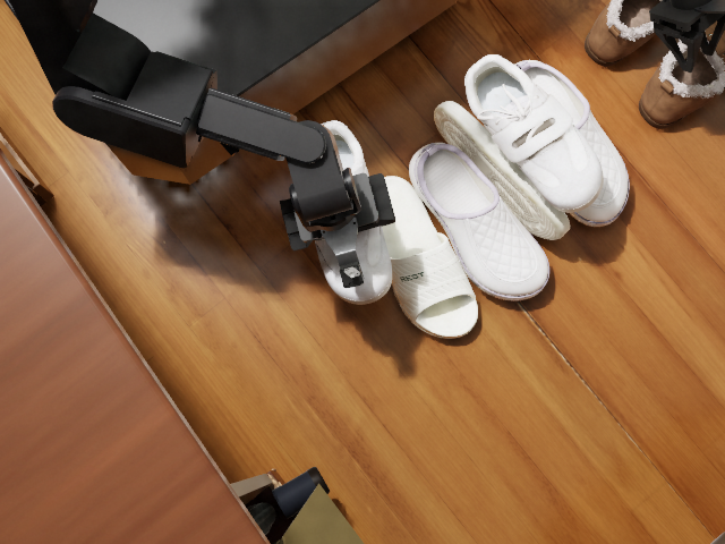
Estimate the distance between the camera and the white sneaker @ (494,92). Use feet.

The white sneaker @ (494,92) lies at roughly 5.1 ft from the camera.

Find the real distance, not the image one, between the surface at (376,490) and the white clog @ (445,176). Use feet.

Between the surface at (376,490) and the white clog @ (445,176), the distance is 1.5 ft.

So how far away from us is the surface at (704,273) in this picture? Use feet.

The estimated depth of the surface at (704,273) from the camera is 5.2 ft.

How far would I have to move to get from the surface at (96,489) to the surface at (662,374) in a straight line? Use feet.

Straight-line distance, the surface at (96,489) to the surface at (662,374): 3.3 ft.

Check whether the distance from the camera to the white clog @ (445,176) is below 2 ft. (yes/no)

no

